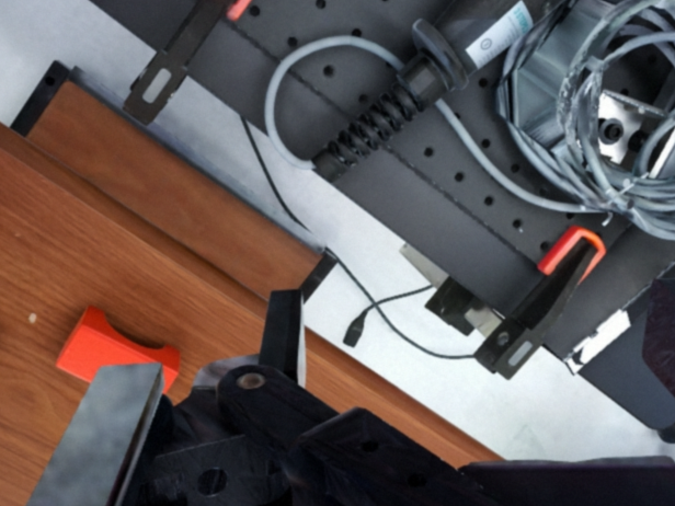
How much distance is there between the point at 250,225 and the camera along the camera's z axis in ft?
3.637

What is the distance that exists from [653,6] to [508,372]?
0.730ft

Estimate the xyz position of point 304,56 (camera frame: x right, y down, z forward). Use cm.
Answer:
(-1.8, -10.8, 38.0)

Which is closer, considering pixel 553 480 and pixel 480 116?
pixel 553 480

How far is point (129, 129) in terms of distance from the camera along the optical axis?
103.6cm

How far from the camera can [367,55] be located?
0.385m

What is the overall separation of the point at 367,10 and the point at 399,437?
0.328 metres

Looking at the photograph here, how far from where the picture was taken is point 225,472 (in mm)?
115

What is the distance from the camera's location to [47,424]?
1.353 ft

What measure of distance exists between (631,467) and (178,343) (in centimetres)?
34.6

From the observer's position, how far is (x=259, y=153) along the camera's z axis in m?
1.126

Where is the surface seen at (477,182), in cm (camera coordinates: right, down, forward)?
(8.5, -4.3, 42.0)

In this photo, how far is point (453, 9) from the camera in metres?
0.361

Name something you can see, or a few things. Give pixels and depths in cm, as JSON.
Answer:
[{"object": "dark grey handheld controller", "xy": [552, 114], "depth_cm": 37.4}]

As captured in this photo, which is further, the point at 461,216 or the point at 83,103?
the point at 83,103

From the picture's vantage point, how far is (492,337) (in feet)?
1.446

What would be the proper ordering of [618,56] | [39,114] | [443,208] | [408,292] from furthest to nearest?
[408,292], [39,114], [443,208], [618,56]
